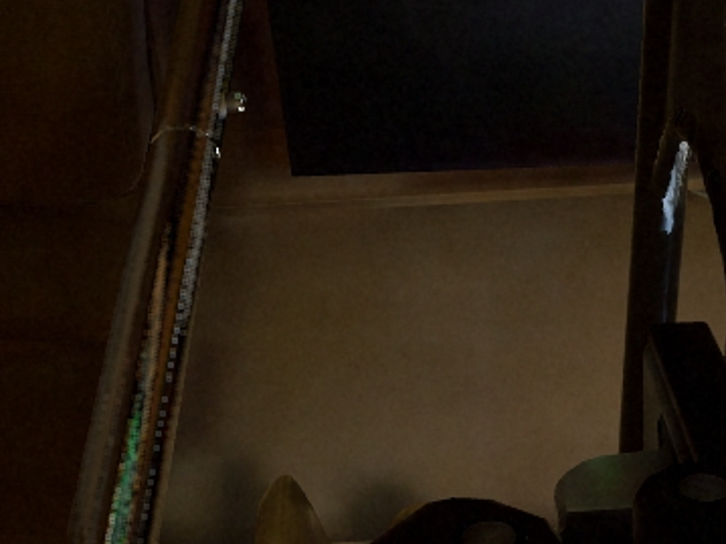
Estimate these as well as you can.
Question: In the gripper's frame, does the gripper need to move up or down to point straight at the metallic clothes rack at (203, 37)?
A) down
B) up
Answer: A) down

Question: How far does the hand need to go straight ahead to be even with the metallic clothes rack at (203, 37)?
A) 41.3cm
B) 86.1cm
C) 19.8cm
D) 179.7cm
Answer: A) 41.3cm

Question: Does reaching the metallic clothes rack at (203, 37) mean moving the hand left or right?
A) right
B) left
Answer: B) left

